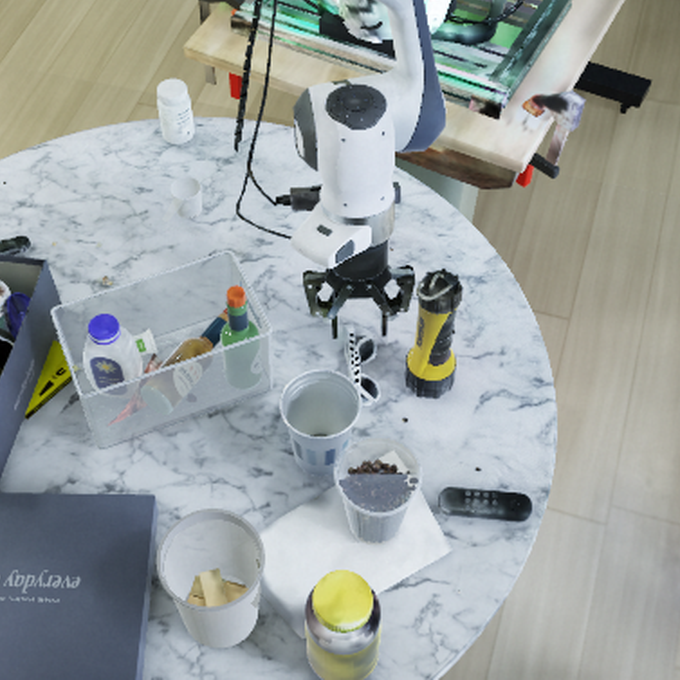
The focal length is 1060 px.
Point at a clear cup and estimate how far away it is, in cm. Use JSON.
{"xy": [361, 496], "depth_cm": 116.5}
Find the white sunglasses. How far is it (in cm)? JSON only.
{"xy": [363, 343], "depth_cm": 143.5}
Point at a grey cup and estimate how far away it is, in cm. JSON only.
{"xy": [332, 413], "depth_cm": 132.6}
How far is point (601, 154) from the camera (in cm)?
259.5
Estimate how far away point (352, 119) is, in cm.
115.8
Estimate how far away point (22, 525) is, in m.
1.285
